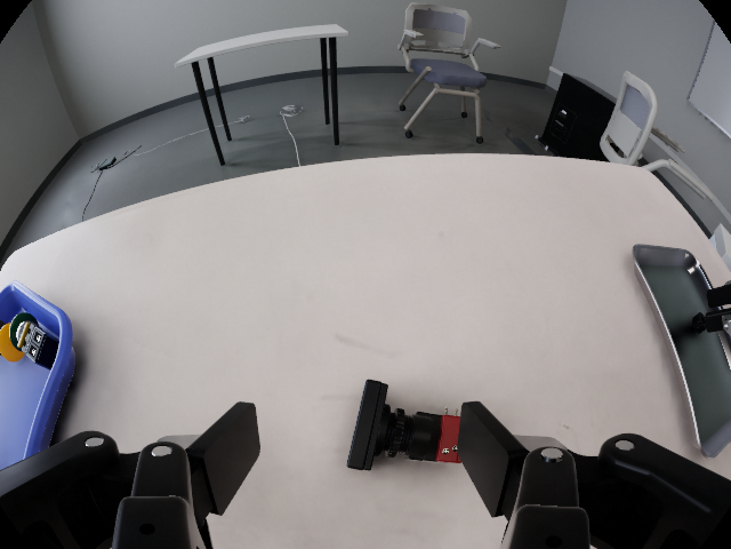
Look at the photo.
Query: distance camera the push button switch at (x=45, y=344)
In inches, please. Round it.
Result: 5 inches
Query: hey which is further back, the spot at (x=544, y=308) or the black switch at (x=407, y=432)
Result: The spot at (x=544, y=308)
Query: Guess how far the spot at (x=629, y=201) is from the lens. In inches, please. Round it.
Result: 12 inches
